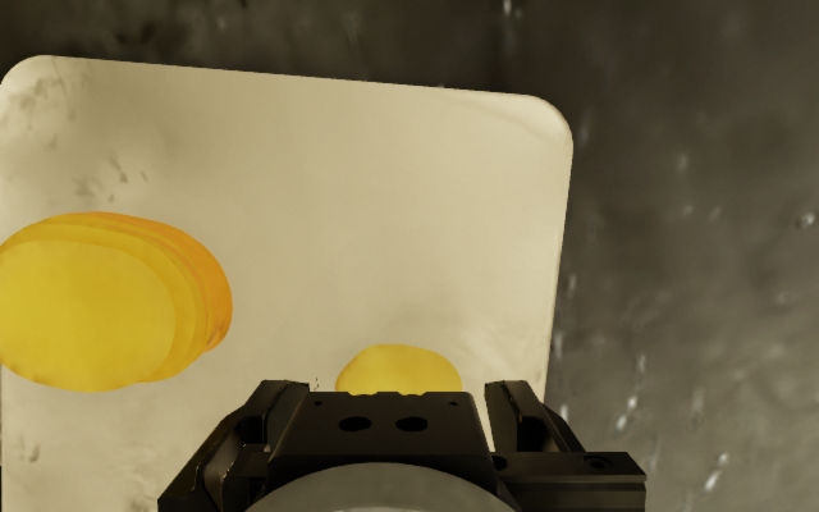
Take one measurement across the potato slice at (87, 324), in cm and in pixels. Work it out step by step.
Real size: about 4.6 cm
Endpoints: (87, 243), (87, 392)
Size in pixels = 392 - 243 = 149 px
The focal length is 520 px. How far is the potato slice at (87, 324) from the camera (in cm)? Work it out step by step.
Distance from the camera = focal length * real size / size in pixels = 520 * 4.6 / 149 = 16.1 cm
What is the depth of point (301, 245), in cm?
19.0
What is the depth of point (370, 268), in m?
0.191
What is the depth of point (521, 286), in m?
0.192
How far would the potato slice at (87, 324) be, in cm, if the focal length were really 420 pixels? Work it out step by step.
Distance from the camera = focal length * real size / size in pixels = 420 * 4.6 / 149 = 13.0 cm
